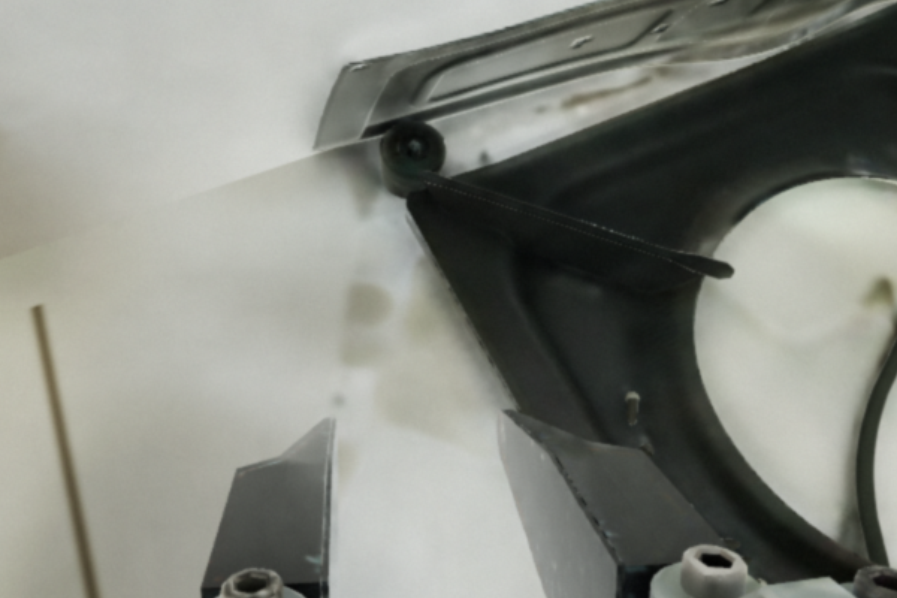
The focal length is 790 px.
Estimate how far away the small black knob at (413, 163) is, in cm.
23.7
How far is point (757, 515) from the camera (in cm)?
20.7
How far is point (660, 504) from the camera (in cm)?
8.7
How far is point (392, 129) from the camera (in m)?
0.24
